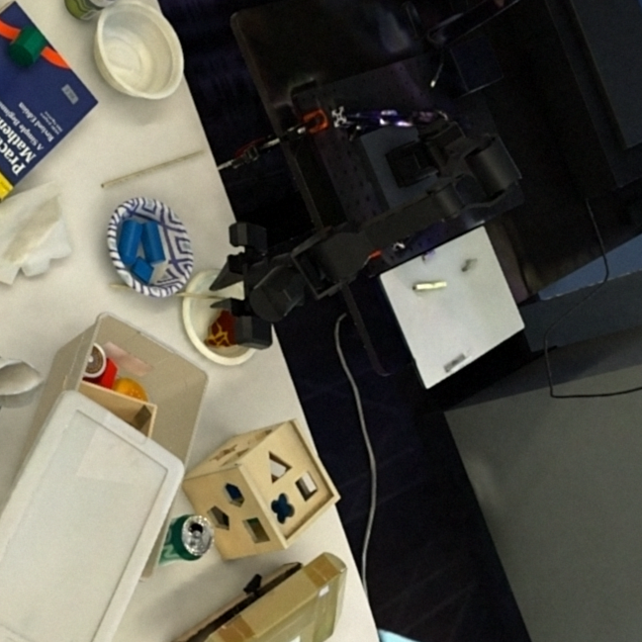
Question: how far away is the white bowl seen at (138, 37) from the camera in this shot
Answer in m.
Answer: 2.19 meters

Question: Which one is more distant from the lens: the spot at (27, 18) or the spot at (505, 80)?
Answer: The spot at (505, 80)

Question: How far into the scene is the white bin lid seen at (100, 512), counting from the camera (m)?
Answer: 1.81 meters

